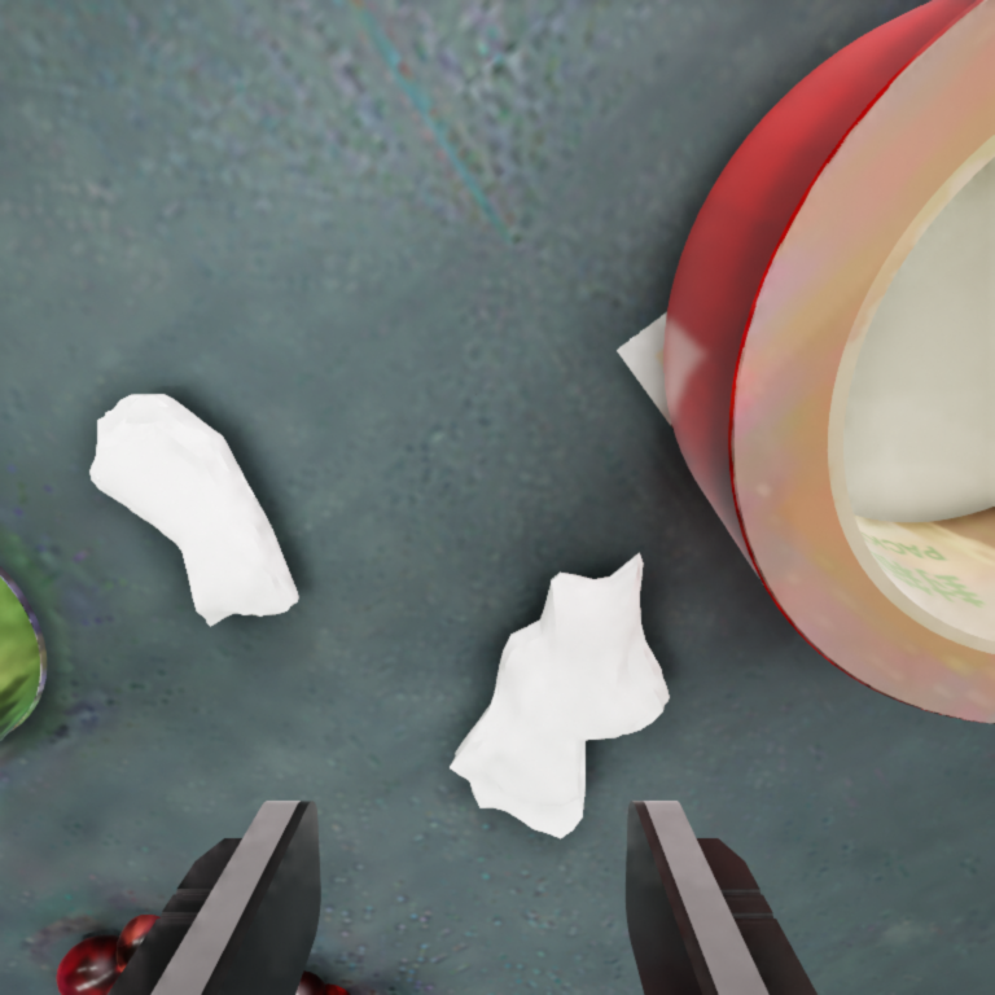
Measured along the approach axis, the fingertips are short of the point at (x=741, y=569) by 55 mm.
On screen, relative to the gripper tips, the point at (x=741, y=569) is higher.
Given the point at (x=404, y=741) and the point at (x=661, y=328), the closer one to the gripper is the point at (x=404, y=741).
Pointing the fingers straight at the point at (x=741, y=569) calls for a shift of 57 mm to the right and 32 mm up.
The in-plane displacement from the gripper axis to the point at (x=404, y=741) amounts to 19 mm to the left and 16 mm down.
